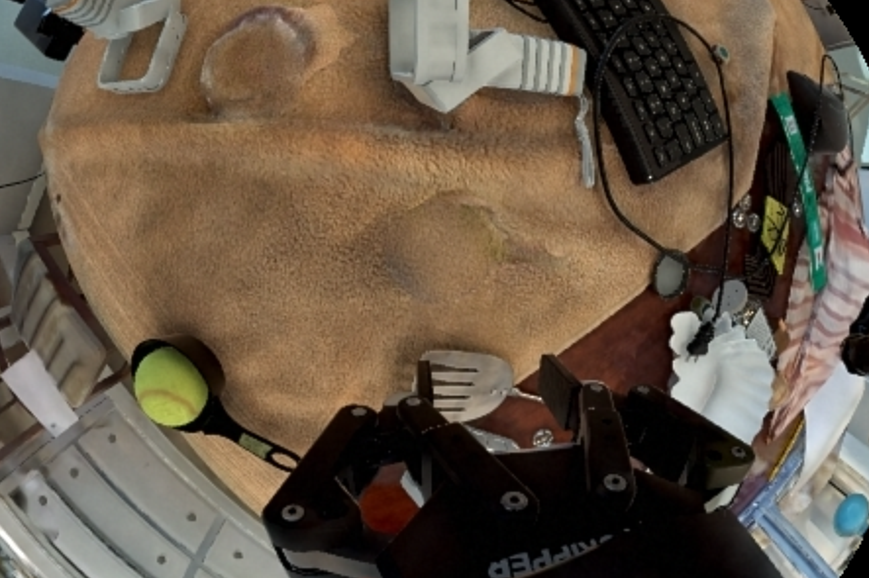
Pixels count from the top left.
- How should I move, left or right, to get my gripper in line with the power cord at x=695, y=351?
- Right, that's it.
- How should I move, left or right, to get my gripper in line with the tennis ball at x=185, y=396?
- Left, that's it.
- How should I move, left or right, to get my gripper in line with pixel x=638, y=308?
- Right, that's it.
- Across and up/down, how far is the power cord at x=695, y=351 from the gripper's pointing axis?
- Shift 9.0 inches to the right and 1.3 inches down.
